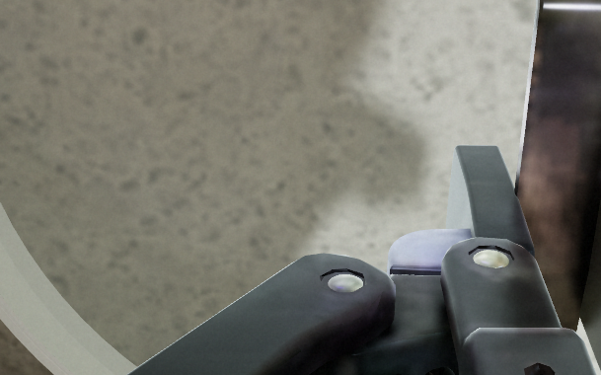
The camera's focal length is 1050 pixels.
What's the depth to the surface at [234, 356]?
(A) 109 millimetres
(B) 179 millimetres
A
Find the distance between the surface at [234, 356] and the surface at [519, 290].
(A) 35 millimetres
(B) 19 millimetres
A
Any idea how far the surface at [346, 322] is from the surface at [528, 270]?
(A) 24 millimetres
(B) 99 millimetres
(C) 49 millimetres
A
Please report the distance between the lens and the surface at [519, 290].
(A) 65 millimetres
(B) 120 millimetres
B
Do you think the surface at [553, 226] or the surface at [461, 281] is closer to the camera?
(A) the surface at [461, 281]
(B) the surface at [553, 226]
A
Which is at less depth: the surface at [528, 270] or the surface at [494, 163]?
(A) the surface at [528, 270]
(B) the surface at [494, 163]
A
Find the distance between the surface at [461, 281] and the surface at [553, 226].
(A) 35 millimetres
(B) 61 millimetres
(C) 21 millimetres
A
